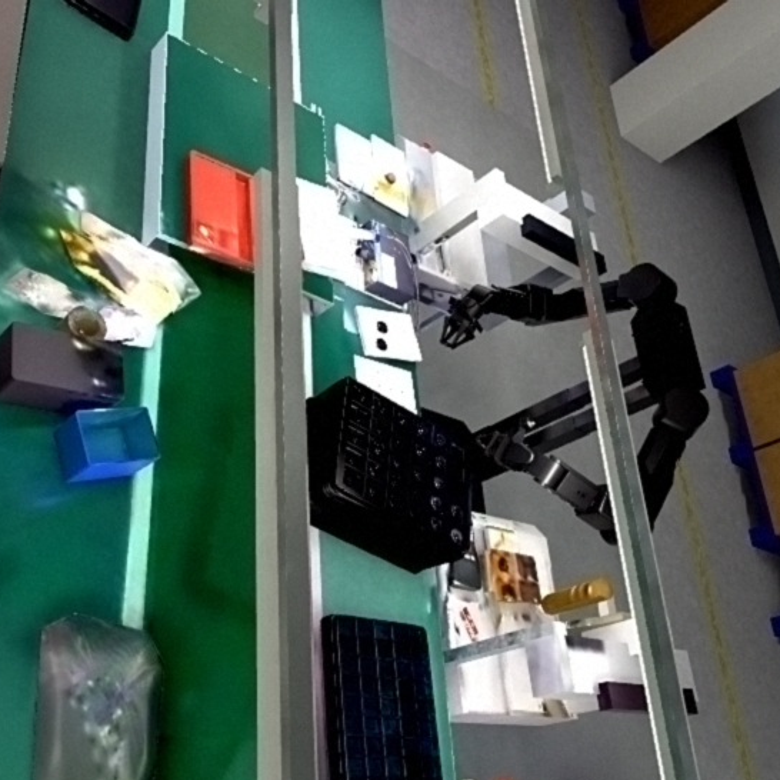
<question>Test: the blue parts bin seen at (130,452) width greater than 42 centimetres?
A) No
B) Yes</question>
<answer>A) No</answer>
<question>Let me know the depth of the blue parts bin seen at (130,452).
A) 222 centimetres
B) 386 centimetres</question>
<answer>A) 222 centimetres</answer>
